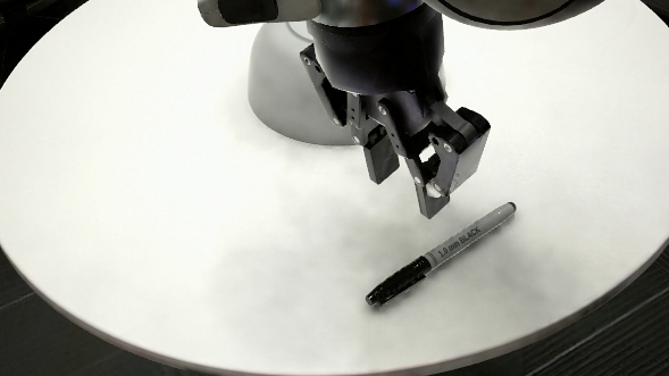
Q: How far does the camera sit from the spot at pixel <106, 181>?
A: 74 cm.
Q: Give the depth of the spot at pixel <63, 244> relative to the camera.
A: 69 cm.
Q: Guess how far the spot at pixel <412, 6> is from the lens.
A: 47 cm.
